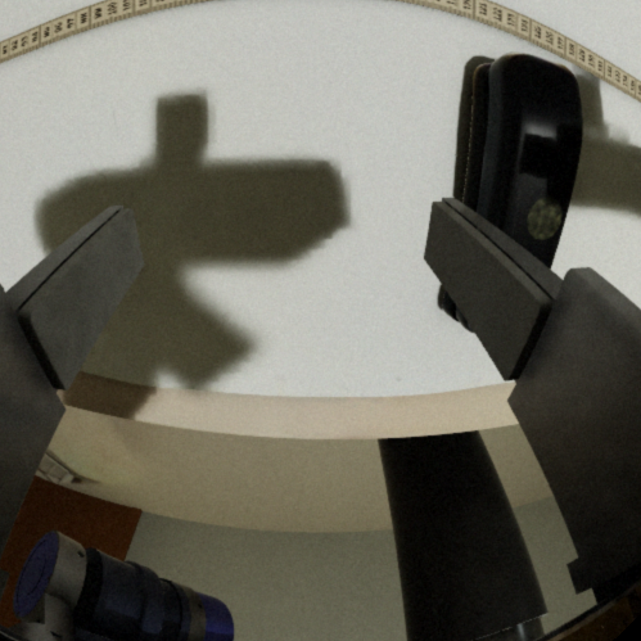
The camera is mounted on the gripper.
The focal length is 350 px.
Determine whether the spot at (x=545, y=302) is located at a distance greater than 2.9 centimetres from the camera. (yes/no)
yes
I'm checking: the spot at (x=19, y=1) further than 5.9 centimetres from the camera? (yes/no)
yes
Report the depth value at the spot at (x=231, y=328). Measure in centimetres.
22.0 centimetres
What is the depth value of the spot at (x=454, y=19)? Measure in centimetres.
13.0 centimetres
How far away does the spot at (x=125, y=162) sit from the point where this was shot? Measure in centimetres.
16.1 centimetres
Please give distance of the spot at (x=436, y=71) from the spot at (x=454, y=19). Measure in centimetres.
3.5 centimetres
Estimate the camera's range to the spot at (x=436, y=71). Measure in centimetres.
14.6 centimetres
